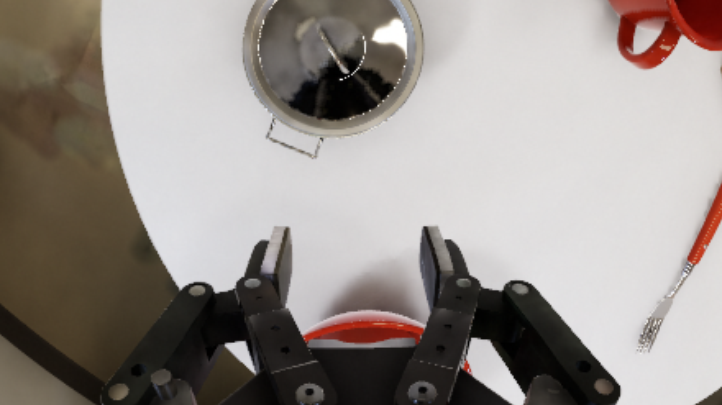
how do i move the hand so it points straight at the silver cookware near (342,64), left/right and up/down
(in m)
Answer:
left 0.007m, up 0.063m
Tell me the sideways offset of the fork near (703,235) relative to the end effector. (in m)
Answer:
right 0.319m
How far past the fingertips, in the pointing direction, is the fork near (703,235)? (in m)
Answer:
0.109m
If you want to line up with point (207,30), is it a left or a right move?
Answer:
left
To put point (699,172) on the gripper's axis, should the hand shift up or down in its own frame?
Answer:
down
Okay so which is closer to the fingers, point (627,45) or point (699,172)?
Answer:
point (627,45)
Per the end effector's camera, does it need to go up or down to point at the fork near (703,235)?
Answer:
down
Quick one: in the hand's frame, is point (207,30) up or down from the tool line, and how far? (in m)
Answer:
up 0.080m
